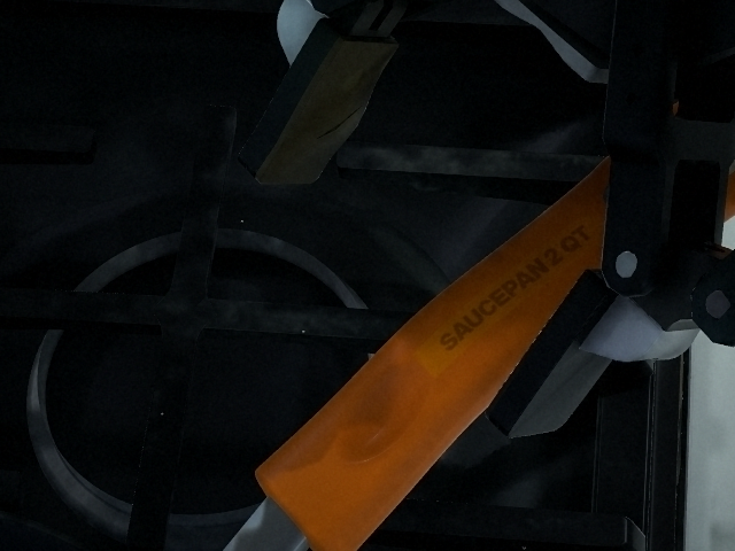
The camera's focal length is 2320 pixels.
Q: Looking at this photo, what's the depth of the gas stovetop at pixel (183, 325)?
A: 0.664 m
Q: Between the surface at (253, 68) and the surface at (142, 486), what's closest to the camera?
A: the surface at (142, 486)
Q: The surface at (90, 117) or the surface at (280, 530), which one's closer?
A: the surface at (280, 530)
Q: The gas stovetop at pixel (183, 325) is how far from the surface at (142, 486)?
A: 0.053 m
